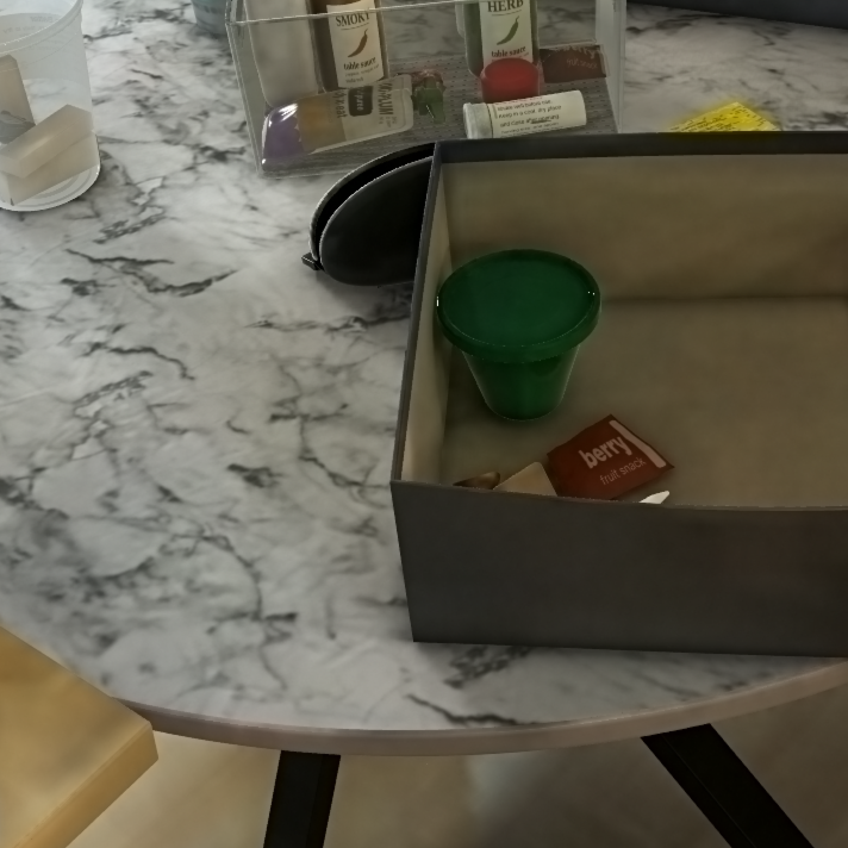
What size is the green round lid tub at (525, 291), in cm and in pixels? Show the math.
Real size ≈ 8.2 cm
Opposite edges: (438, 291), (576, 356)
Size in the image = √((576 - 438)² + (356 - 291)²) = 153 px
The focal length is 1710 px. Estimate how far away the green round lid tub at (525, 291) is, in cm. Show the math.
Depth = focal length · real size / size in the image = 1710 · 8.2 / 153 = 91.6 cm
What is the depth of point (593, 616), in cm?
79.6
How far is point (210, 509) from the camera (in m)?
0.928
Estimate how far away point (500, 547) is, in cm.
77.4
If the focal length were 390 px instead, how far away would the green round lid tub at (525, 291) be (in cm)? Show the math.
Depth = focal length · real size / size in the image = 390 · 8.2 / 153 = 20.9 cm
